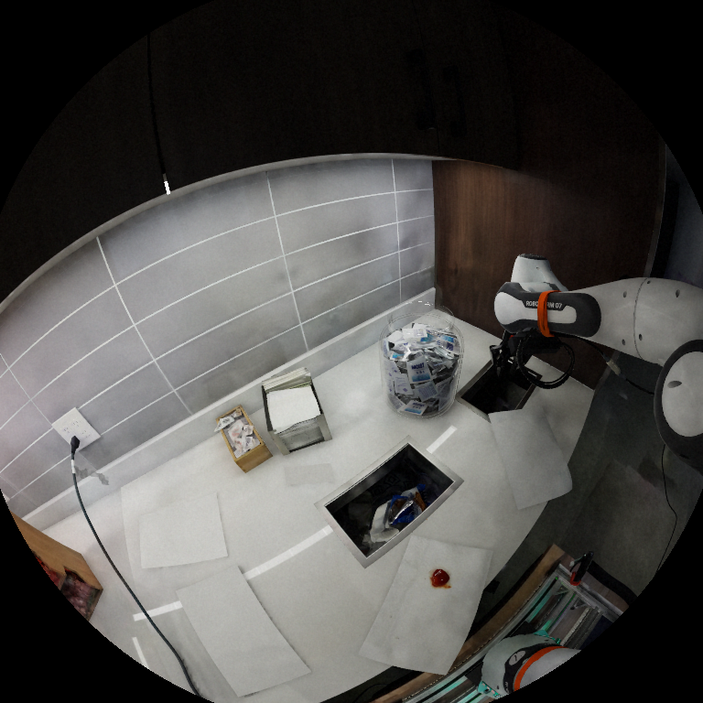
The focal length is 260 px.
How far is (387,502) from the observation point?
24.74 inches

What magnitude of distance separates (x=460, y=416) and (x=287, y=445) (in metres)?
0.460

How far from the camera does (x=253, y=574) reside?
0.374 metres

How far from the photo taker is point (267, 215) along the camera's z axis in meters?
0.535

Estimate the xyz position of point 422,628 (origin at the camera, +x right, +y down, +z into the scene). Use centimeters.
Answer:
(12.7, 49.6, 26.1)

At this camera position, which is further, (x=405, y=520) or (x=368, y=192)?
(x=368, y=192)

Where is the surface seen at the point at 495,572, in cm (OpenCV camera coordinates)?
(28.0, 42.9, 31.8)

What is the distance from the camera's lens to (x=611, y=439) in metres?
1.125

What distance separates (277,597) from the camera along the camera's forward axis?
0.335 m

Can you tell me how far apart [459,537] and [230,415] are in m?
0.666

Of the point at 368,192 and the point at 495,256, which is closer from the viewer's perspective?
the point at 368,192

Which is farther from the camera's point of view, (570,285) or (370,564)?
(570,285)

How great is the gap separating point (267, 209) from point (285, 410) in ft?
1.594

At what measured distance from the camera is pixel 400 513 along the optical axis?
594 millimetres

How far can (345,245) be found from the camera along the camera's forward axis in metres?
0.706

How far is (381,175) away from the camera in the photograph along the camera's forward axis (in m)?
0.655

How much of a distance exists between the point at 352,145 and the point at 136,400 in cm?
72.6
